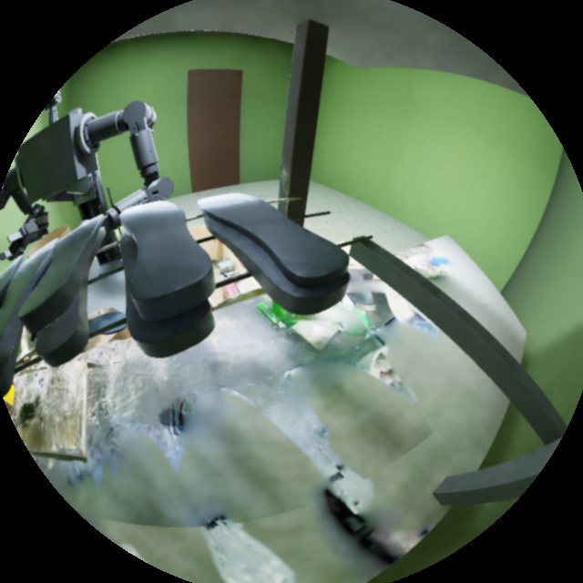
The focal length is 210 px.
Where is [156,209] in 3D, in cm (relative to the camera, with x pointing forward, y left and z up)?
(22.3, 17.6, 10.6)

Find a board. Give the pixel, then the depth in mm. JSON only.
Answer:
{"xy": [75, 394], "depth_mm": 234}

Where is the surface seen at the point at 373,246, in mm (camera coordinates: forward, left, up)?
(262, -108, 60)

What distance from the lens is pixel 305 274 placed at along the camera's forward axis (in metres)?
0.149

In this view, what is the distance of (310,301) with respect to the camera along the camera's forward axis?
0.484 ft

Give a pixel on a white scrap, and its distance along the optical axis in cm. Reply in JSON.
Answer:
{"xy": [309, 331], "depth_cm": 44.0}

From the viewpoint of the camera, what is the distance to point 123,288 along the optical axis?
76.7 cm

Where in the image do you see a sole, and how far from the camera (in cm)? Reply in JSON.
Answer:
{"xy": [158, 291], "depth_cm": 10.9}

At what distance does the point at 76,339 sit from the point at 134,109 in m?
0.711

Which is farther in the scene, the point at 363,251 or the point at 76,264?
the point at 363,251

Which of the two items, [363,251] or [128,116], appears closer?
[363,251]

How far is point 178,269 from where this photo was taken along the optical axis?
0.129m

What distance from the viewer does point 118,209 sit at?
0.390m

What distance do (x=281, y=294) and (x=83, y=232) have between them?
25.7 centimetres

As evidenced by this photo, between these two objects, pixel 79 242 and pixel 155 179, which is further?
pixel 155 179

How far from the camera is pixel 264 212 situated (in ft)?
0.807

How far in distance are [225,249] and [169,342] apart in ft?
3.265

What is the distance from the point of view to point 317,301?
0.492 ft

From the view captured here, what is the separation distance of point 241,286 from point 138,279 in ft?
2.459

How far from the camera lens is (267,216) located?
0.237m
